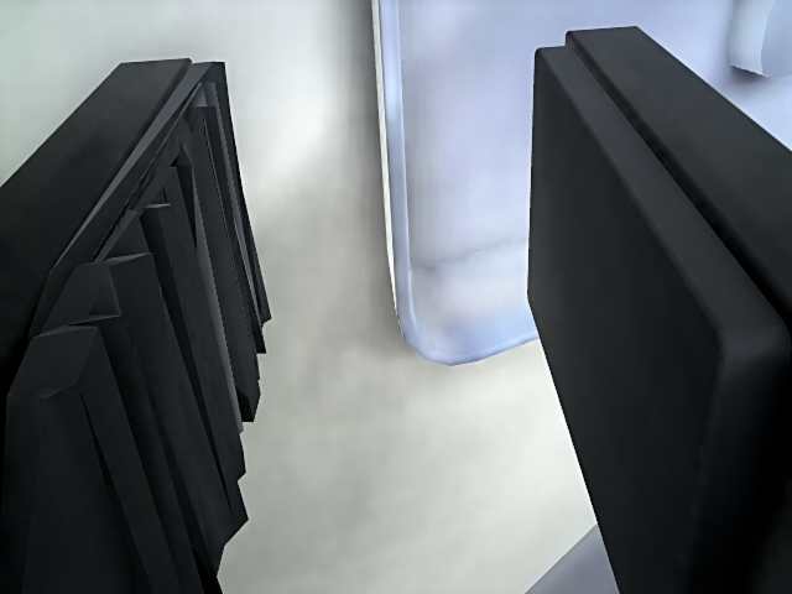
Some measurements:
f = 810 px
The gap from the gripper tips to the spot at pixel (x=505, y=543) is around 12.2 cm.
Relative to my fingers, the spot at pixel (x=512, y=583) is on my right.
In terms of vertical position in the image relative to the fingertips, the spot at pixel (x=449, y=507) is further down.
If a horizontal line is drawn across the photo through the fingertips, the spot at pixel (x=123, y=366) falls below it.
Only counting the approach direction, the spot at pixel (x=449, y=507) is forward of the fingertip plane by 4.3 cm.
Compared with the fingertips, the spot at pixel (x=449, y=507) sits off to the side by 1.3 cm right.
